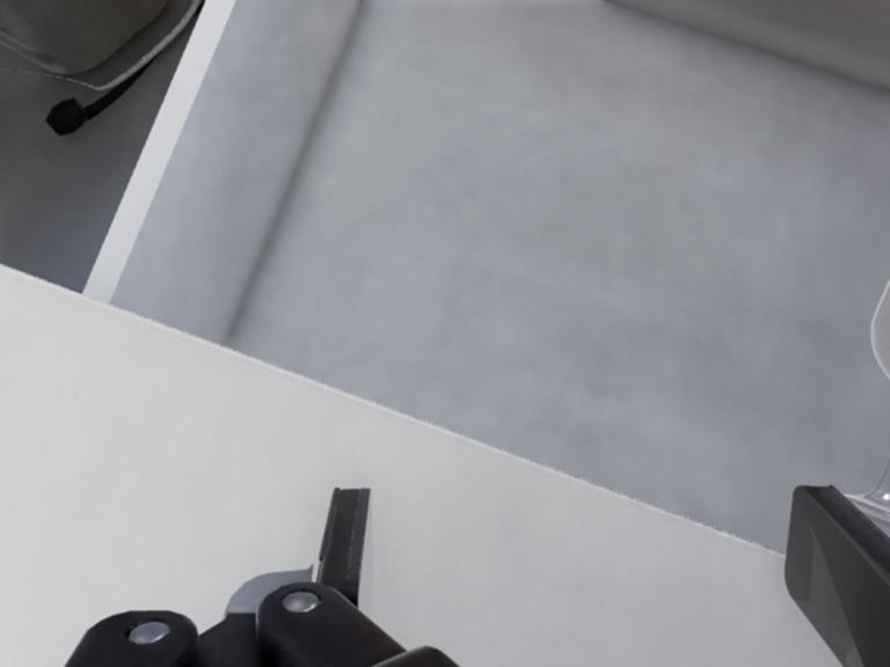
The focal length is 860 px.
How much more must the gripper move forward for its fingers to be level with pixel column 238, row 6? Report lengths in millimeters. About 169 millimeters
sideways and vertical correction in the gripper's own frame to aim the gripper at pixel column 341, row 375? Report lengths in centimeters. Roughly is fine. Left: 7 centimeters, down: 4 centimeters
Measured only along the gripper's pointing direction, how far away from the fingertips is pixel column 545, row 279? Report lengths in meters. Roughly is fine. About 0.25 meters
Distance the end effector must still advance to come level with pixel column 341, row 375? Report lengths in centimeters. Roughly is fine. About 24 centimeters
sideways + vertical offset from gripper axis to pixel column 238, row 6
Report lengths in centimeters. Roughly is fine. Left: 9 centimeters, up: 11 centimeters
